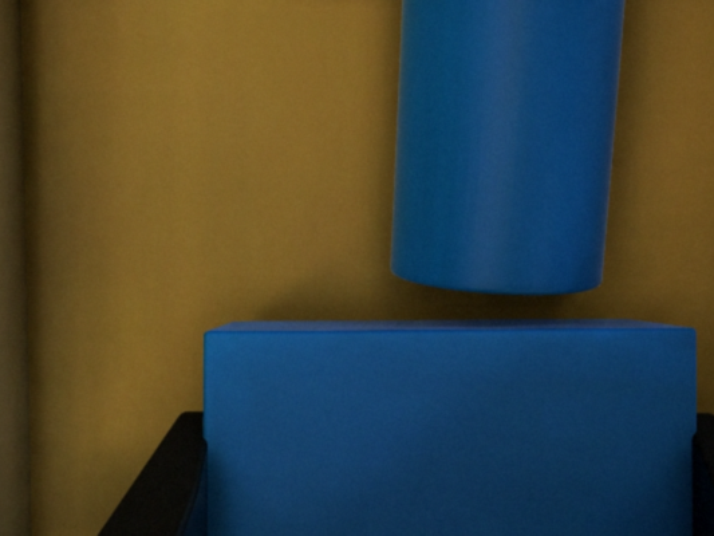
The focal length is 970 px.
Operator: pixel (x=121, y=58) further from lens than pixel (x=434, y=491)
A) No B) Yes
Robot: B
Operator: How much distance separates the camera from the blue cylinder at (x=497, y=127)?
A) 24.8 centimetres B) 12.0 centimetres C) 5.9 centimetres
Robot: B
Operator: what is distance of pixel (x=671, y=34) to the camera
A) 1.9 centimetres B) 7.4 centimetres C) 3.7 centimetres D) 14.7 centimetres
Robot: D
Operator: From this vantage point, how far off is pixel (x=27, y=198)?
A) 32.4 centimetres B) 15.1 centimetres C) 69.6 centimetres
Robot: B
Operator: The blue cylinder at (x=497, y=127) is how far from pixel (x=426, y=97)?
Robot: 1.1 centimetres
